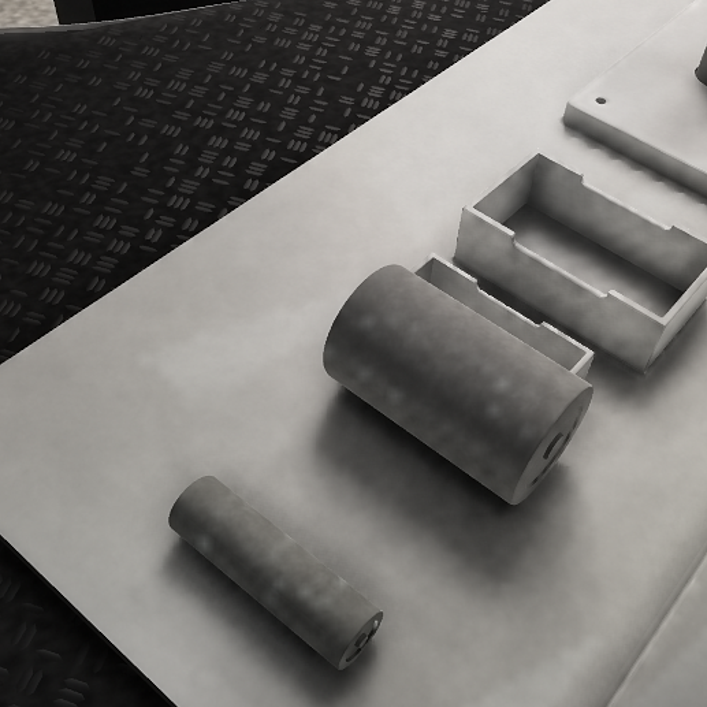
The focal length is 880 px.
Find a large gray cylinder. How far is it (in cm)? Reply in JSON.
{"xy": [490, 379], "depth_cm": 19.6}
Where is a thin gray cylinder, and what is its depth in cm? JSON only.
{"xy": [267, 580], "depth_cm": 18.3}
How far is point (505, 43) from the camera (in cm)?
34.3
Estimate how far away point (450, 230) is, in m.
0.273
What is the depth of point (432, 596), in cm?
19.7
